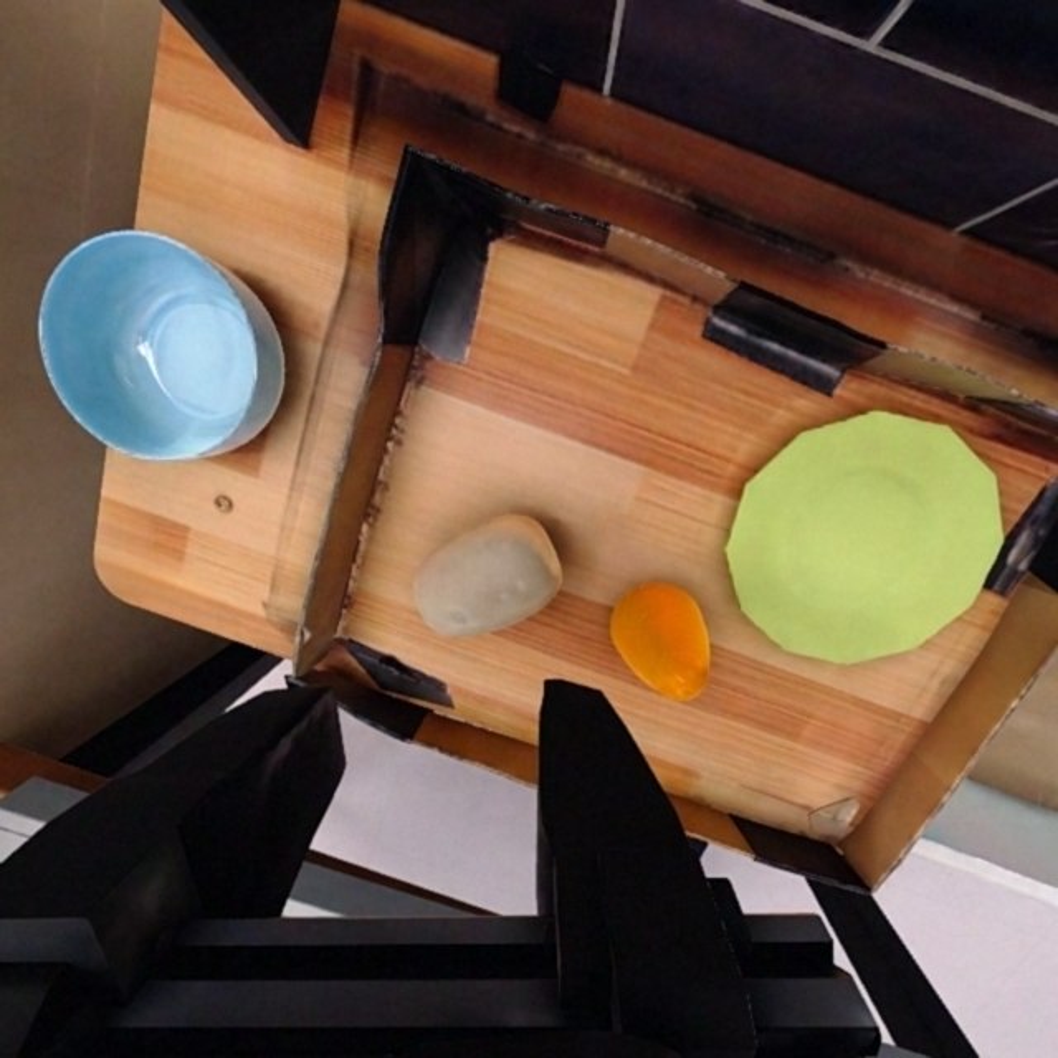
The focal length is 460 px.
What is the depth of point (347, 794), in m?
0.870
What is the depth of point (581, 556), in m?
0.188
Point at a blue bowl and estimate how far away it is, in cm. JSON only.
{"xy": [109, 306], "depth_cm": 16.5}
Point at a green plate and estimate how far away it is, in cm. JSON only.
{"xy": [898, 543], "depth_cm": 17.7}
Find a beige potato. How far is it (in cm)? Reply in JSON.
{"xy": [467, 574], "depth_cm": 15.3}
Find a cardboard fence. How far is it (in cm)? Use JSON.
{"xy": [420, 215], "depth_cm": 15.0}
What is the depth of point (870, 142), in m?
0.133
